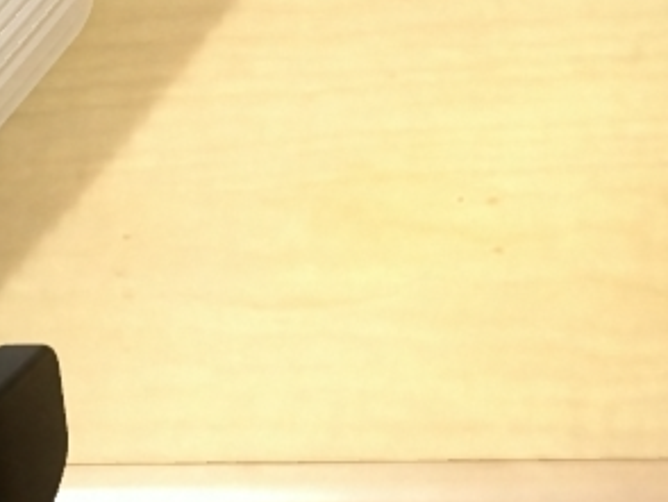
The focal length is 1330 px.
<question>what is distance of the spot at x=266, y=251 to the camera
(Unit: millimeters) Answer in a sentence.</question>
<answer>The distance from the camera to the spot at x=266, y=251 is 415 mm.</answer>
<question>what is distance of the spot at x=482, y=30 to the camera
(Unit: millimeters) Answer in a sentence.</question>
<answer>The distance from the camera to the spot at x=482, y=30 is 441 mm.</answer>
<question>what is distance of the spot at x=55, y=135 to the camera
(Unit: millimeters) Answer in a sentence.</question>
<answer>The distance from the camera to the spot at x=55, y=135 is 439 mm.</answer>
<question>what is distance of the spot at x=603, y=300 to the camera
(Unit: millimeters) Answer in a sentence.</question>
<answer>The distance from the camera to the spot at x=603, y=300 is 398 mm.</answer>
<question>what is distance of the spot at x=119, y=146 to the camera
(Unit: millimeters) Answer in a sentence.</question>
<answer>The distance from the camera to the spot at x=119, y=146 is 435 mm.</answer>
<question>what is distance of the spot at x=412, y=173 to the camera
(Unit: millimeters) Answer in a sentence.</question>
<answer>The distance from the camera to the spot at x=412, y=173 is 421 mm.</answer>
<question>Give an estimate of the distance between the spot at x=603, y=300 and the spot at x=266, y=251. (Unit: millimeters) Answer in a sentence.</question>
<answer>A string stretched from the spot at x=603, y=300 to the spot at x=266, y=251 would measure 104 mm.</answer>
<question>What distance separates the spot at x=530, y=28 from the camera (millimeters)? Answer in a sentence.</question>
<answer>The photo places the spot at x=530, y=28 at a depth of 439 mm.</answer>
